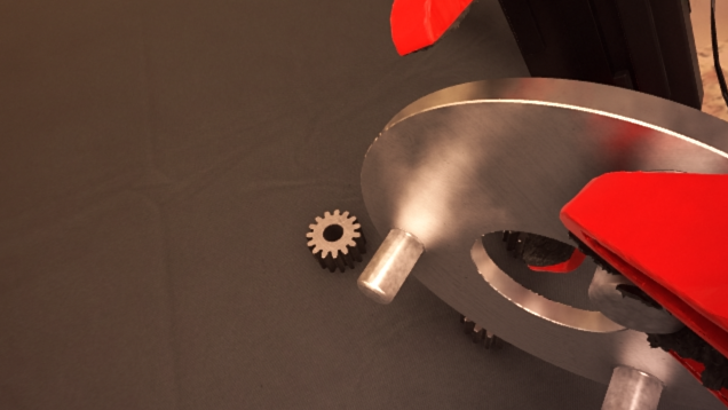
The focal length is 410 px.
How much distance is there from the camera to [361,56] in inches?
18.41

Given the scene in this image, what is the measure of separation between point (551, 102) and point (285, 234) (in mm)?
291

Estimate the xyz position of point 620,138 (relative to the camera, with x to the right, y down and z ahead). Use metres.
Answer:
(0.046, -0.012, 0.072)

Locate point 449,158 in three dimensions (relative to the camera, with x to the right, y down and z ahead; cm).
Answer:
(2.2, -1.2, 10.4)

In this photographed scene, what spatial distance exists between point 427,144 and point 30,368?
1.198 ft

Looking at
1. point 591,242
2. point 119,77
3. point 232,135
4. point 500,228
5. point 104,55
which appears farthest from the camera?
point 104,55

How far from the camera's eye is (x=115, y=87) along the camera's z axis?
0.518 meters

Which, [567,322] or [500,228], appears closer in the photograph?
[500,228]

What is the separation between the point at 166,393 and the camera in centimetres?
28.6

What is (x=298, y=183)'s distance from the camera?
37.5cm

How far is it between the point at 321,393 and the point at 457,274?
0.522 ft

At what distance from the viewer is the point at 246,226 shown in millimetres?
357

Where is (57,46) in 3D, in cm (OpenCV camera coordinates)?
(-42.4, -21.9, 60.4)

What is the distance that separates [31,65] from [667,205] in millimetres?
743

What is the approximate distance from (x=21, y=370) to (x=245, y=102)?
301mm

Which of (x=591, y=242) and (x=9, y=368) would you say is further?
(x=9, y=368)

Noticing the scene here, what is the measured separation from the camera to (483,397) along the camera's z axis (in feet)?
0.805

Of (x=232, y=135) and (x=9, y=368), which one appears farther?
(x=232, y=135)

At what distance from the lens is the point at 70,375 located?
30.7 cm

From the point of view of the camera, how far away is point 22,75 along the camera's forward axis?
0.574 m

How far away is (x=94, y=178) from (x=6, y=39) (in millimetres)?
398

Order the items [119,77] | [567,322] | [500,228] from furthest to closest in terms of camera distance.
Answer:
[119,77], [567,322], [500,228]

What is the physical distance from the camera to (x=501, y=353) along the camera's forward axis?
25.8cm
